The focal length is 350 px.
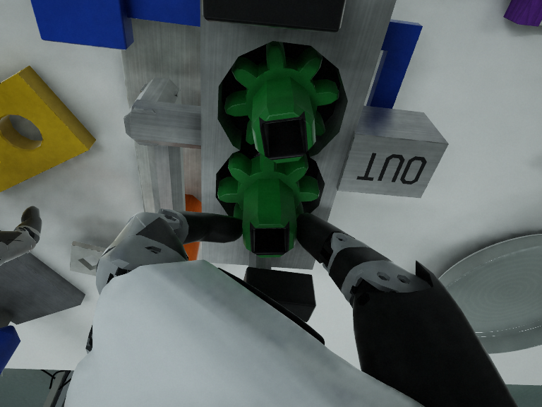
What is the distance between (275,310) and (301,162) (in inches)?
3.58

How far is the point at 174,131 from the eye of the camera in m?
0.152

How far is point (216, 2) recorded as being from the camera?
0.273 feet

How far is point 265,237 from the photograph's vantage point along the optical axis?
0.490ft

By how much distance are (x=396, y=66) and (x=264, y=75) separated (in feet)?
0.231

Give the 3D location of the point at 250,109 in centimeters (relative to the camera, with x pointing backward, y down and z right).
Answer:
(-14.2, -3.9, -0.8)

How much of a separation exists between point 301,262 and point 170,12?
0.458 feet

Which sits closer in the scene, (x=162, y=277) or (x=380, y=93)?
(x=162, y=277)

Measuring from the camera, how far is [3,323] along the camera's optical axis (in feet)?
1.171

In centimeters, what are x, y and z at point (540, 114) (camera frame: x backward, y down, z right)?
(-24.2, -6.2, 18.8)

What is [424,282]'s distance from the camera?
11.2 cm

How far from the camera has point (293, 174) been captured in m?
0.152

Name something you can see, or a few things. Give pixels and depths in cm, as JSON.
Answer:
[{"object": "yellow rectangular plate", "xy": [31, 160], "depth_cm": 24.3}, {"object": "green rotor", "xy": [280, 194], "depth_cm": 14.5}]

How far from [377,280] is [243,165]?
7.5 centimetres

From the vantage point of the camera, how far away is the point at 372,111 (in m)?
0.162

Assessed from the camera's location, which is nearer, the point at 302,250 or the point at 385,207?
the point at 302,250

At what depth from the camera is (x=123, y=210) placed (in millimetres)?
293
